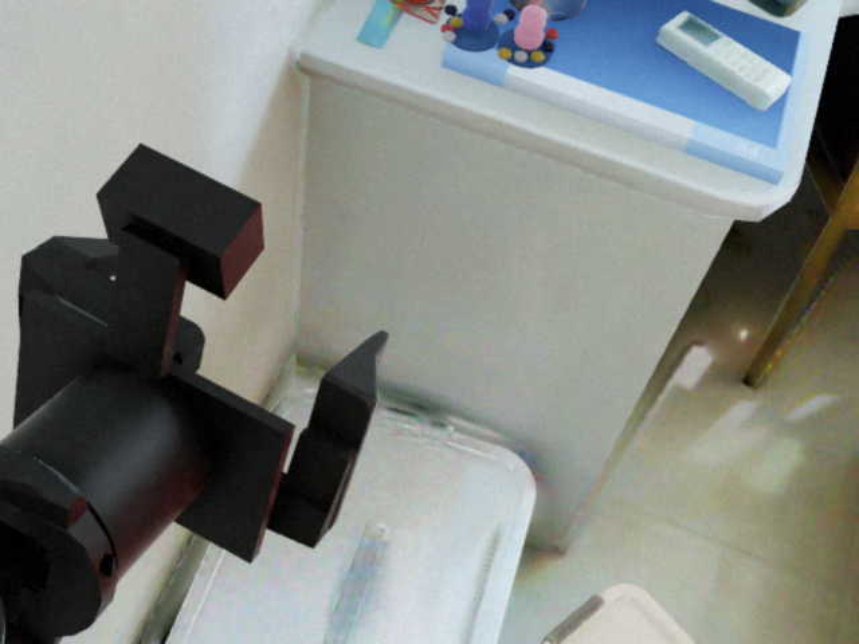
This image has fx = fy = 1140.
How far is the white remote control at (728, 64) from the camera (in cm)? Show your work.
Actual size ≈ 12.2 cm
Opposite edges: (664, 24), (779, 96)
Size in pixels = √((779 - 664)² + (96 - 24)²) = 136 px
Depth = focal length × actual size / size in pixels = 1140 × 12.2 / 136 = 102.3 cm
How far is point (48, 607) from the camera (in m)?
0.345
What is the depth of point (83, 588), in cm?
33.3
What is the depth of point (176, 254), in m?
0.326
